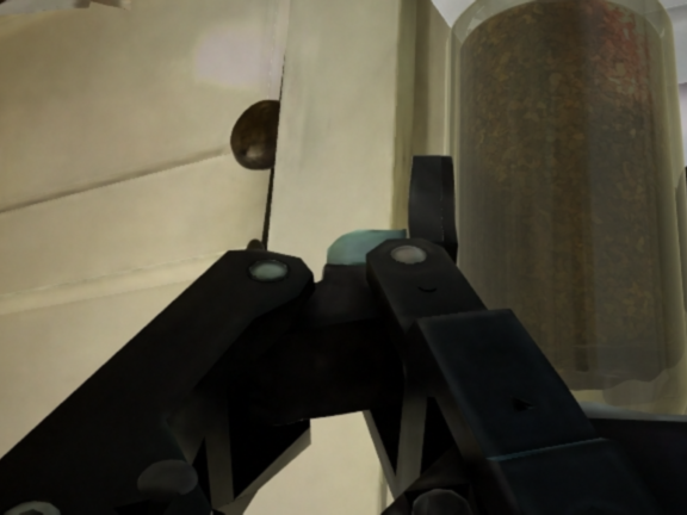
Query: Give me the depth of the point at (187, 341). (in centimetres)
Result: Close to 10.4 centimeters.
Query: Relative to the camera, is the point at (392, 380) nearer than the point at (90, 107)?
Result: Yes
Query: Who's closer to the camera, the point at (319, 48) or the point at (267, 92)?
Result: The point at (319, 48) is nearer.
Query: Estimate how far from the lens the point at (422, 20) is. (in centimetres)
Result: 58.2 centimeters from the camera.
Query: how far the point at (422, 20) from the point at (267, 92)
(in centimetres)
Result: Roughly 24.5 centimeters.
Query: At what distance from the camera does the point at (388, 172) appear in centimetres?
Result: That's 52.7 centimeters.
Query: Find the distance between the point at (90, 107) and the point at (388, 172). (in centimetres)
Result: Approximately 50.4 centimeters.
